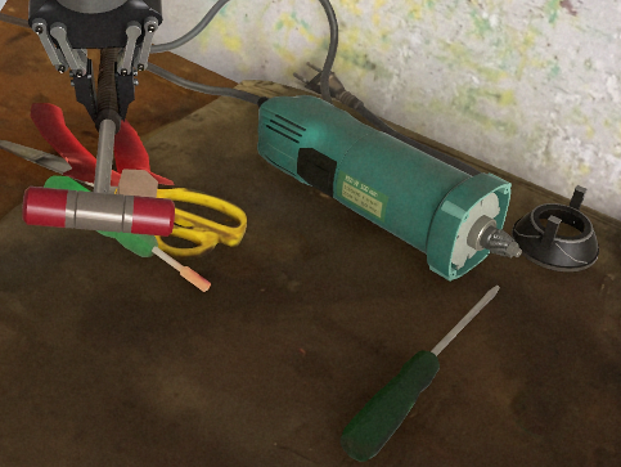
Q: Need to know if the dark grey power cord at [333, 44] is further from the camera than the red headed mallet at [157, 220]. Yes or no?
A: yes
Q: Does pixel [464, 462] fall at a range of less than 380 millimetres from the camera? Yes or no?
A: no
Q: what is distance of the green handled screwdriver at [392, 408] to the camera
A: 580 millimetres
